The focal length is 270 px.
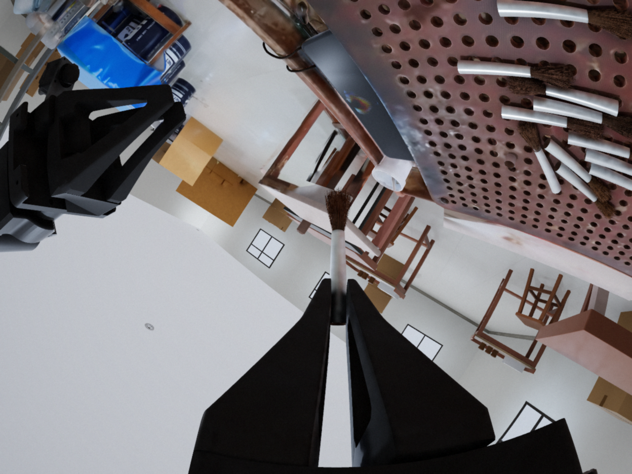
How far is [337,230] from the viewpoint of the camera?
0.404ft

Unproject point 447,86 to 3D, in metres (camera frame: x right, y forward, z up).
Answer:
(0.085, 0.143, 0.097)

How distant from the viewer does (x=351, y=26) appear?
138 millimetres

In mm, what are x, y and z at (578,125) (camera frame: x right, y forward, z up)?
(143, 91, 61)

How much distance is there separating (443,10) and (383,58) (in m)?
0.062

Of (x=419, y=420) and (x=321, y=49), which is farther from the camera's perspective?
(x=321, y=49)

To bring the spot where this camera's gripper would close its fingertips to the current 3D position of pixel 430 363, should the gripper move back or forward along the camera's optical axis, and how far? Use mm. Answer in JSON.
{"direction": "back", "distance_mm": 59}

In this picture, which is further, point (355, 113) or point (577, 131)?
point (355, 113)

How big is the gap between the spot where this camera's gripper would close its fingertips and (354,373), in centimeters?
3.5

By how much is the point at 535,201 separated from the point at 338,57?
21.2 cm

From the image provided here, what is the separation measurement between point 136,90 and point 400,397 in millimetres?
183

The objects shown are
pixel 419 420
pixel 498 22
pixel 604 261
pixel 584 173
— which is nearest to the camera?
pixel 419 420

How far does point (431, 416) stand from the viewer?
0.120 feet

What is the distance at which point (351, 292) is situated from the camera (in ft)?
0.302

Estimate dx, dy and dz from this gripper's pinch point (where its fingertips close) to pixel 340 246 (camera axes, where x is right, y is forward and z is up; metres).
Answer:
(0.001, 0.009, 0.018)

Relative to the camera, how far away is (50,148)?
97 mm

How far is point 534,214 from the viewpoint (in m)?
0.196

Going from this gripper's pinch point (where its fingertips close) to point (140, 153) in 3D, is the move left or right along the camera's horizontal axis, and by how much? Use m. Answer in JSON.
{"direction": "left", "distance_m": 0.123}

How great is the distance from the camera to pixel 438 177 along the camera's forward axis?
0.256m

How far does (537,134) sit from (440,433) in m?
0.180

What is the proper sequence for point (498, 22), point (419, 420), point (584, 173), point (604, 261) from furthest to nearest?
point (604, 261), point (584, 173), point (498, 22), point (419, 420)

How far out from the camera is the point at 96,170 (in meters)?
0.114

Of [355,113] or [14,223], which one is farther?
[355,113]

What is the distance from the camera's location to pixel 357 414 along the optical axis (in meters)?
0.078

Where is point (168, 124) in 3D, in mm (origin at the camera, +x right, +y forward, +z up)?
(-95, 148, 72)

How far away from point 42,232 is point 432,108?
297 mm
